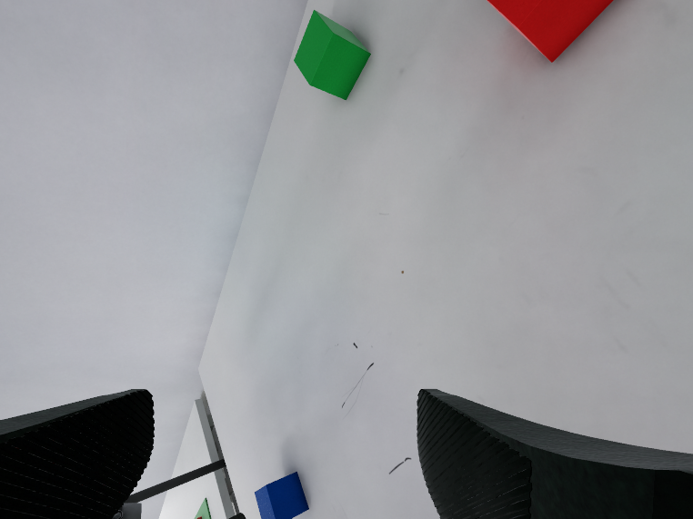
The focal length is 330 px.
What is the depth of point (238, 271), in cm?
61.4
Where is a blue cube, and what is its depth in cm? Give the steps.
Position in the image: (279, 505)
Edge pixels: (259, 510), (303, 491)
Apparent span = √((303 - 259)² + (510 - 491)²) = 48 px
True span ≈ 6.6 cm
Distance from the camera = focal length · true span / apparent span = 330 · 6.6 / 48 = 45.4 cm
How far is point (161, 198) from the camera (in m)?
0.499
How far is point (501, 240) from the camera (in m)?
0.233
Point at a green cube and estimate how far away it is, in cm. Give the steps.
Position in the image: (343, 60)
Edge pixels: (301, 41), (360, 73)
Apparent span = √((360 - 301)² + (73 - 41)²) = 67 px
True span ≈ 6.9 cm
Distance from the camera = focal length · true span / apparent span = 330 · 6.9 / 67 = 34.0 cm
